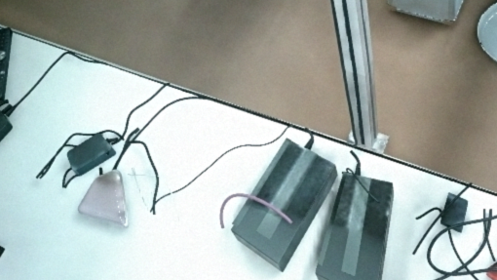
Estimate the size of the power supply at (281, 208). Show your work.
Actual size ≈ 23.4 cm
Opposite edges: (254, 252), (316, 154)
Apparent size = sqrt((316 - 254)^2 + (252 - 154)^2) = 116 px
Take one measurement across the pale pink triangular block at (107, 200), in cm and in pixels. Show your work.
Actual size ≈ 11.4 cm
Opposite edges: (102, 220), (117, 169)
Apparent size = sqrt((117 - 102)^2 + (220 - 169)^2) = 53 px
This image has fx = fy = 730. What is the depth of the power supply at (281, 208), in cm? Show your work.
Distance from the camera = focal length * actual size / apparent size = 730 * 23.4 / 116 = 147.3 cm
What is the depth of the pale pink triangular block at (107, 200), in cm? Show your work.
Distance from the camera = focal length * actual size / apparent size = 730 * 11.4 / 53 = 157.0 cm
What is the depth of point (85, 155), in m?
1.619
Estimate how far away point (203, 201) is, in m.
1.548
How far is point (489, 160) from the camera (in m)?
1.481
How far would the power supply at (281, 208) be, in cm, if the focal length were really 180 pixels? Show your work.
Distance from the camera = focal length * actual size / apparent size = 180 * 23.4 / 116 = 36.3 cm
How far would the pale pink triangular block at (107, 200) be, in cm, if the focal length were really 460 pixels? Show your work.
Distance from the camera = focal length * actual size / apparent size = 460 * 11.4 / 53 = 98.9 cm
